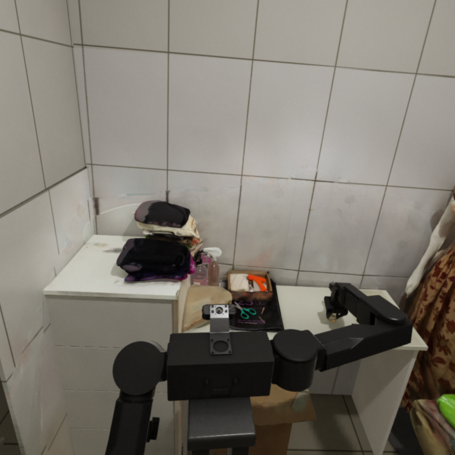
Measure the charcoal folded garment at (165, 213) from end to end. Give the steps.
Real size ≈ 22.4 cm
Edge pixels: (136, 209), (188, 217)
Size in the image = sqrt((188 - 136)^2 + (217 - 209)^2) = 53 px
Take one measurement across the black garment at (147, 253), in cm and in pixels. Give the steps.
Real size ≈ 23.3 cm
Edge pixels: (120, 253), (181, 253)
Size in the image = 181 - 120 = 61 px
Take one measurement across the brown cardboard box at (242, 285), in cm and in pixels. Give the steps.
Real size ≈ 20.9 cm
Edge pixels: (227, 285), (271, 285)
Size in the image = 271 - 227 = 44 px
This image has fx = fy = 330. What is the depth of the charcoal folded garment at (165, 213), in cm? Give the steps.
Distance = focal length * real size / size in the image = 330 * 22.4 / 53 = 139.5 cm
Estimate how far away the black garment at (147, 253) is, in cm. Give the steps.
Distance = focal length * real size / size in the image = 330 * 23.3 / 61 = 126.0 cm
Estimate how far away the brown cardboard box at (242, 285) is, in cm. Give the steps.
Distance = focal length * real size / size in the image = 330 * 20.9 / 44 = 156.7 cm
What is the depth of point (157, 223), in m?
1.374
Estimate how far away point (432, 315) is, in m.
1.417
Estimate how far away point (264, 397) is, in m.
1.212
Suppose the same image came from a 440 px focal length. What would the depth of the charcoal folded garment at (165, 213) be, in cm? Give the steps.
Distance = focal length * real size / size in the image = 440 * 22.4 / 53 = 186.0 cm
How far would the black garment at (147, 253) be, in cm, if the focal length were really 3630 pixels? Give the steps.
Distance = focal length * real size / size in the image = 3630 * 23.3 / 61 = 1386.5 cm
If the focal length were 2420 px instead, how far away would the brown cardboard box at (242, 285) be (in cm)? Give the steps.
Distance = focal length * real size / size in the image = 2420 * 20.9 / 44 = 1149.5 cm
